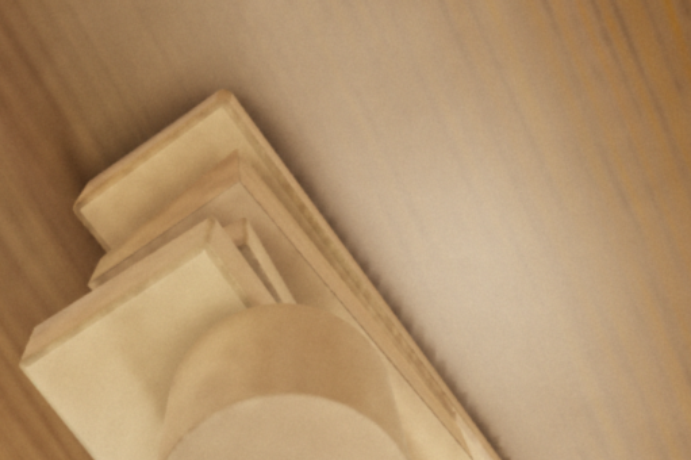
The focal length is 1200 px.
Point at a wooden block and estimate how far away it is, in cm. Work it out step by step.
Location: (111, 336)
Edge pixels: (76, 438), (264, 286)
Apparent size = √((264 - 76)² + (438 - 286)²) = 242 px
Real size ≈ 3.2 cm
Distance from the camera = focal length · real size / apparent size = 1200 · 3.2 / 242 = 15.9 cm
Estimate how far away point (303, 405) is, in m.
0.124
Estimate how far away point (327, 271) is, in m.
0.189
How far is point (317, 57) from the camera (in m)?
0.196
